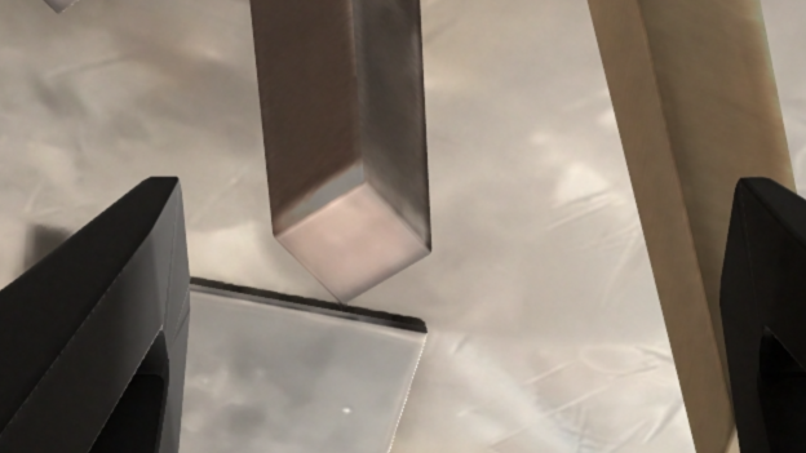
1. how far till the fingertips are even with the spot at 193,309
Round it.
10 inches
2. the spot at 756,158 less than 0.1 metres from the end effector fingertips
No
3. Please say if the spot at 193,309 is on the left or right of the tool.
Left
